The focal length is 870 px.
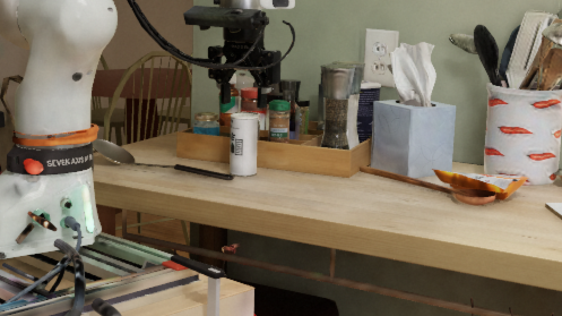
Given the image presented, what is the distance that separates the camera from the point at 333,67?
1.600m

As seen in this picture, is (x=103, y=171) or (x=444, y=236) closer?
(x=444, y=236)

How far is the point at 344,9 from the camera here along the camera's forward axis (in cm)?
183.6

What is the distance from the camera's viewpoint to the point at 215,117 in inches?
67.55

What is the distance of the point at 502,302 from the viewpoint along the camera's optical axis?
69.98 inches

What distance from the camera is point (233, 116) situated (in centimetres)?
157.3

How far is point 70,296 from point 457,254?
53.3 centimetres

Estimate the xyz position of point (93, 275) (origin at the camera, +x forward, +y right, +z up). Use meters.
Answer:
(1.263, -0.270, -0.169)

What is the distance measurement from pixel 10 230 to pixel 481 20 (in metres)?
0.972

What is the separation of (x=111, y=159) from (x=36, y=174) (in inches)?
14.81

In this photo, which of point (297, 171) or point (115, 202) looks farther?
point (297, 171)

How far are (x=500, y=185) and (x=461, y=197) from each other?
69mm

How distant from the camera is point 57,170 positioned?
4.243 ft

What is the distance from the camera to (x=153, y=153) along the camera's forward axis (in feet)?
5.790

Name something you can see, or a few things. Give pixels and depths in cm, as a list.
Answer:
- white shaker container (247, 153): 157.8 cm

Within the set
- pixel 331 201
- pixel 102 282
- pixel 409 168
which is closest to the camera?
pixel 102 282

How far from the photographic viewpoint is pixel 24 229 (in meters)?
1.249

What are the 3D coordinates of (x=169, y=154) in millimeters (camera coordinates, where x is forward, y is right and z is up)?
(1758, -225, 7)
